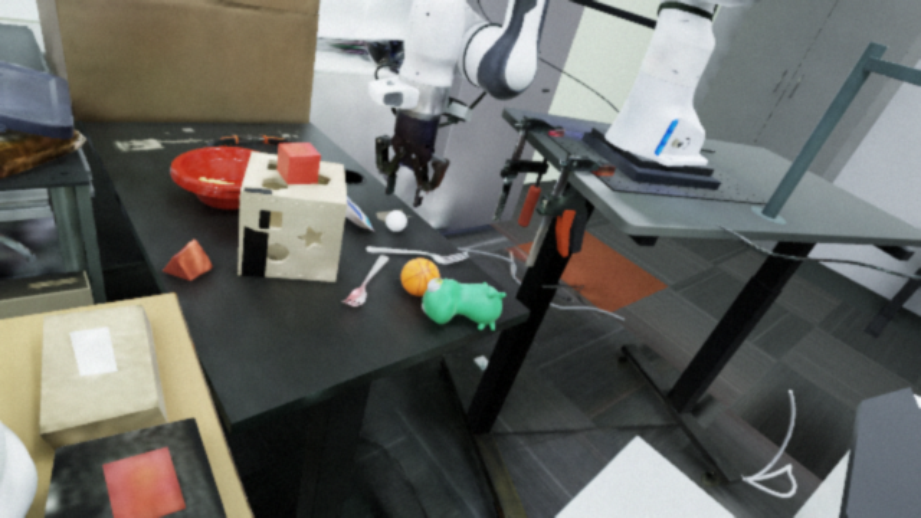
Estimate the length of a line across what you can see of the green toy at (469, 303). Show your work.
Real size: about 12.3 cm
Endpoints: (423, 297), (502, 308)
Apparent size = sqrt((502 - 423)^2 + (308 - 297)^2) = 80 px
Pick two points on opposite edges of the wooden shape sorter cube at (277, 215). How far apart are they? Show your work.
Real size: about 14.2 cm
Endpoints: (239, 213), (343, 220)
Apparent size = sqrt((343 - 239)^2 + (220 - 213)^2) = 104 px
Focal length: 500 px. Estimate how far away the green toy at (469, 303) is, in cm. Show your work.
Distance from the camera = focal length * real size / apparent size = 500 * 12.3 / 80 = 76.9 cm
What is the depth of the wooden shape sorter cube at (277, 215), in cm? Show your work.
Distance from the camera = focal length * real size / apparent size = 500 * 14.2 / 104 = 68.3 cm
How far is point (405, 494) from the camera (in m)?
1.30
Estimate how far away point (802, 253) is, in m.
1.35
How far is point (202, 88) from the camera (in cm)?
111.9
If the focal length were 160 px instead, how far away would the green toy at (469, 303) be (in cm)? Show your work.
Distance from the camera = focal length * real size / apparent size = 160 * 12.3 / 80 = 24.6 cm
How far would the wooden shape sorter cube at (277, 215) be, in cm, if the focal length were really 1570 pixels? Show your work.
Distance from the camera = focal length * real size / apparent size = 1570 * 14.2 / 104 = 214.4 cm
